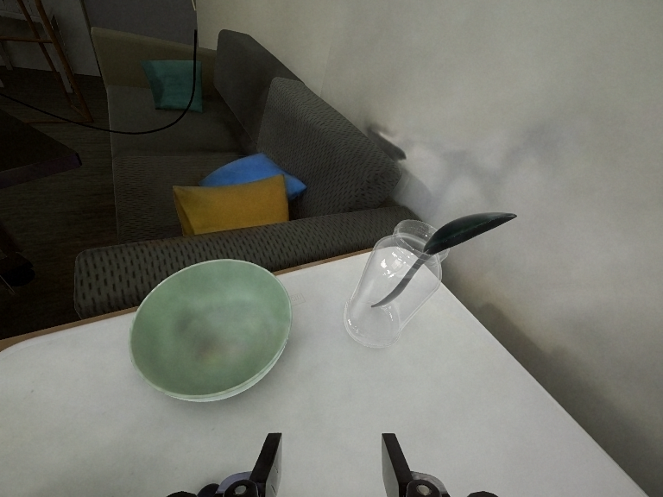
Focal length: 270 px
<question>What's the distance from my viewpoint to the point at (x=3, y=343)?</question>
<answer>Around 30.4 centimetres.</answer>
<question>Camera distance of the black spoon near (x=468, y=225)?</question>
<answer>20.9 centimetres from the camera.</answer>
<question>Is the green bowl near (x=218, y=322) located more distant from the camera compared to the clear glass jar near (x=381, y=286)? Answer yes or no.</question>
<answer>Yes</answer>
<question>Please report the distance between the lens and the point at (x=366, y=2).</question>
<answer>I'd estimate 80.3 centimetres.</answer>
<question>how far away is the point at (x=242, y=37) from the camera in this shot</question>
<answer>135.2 centimetres from the camera.</answer>
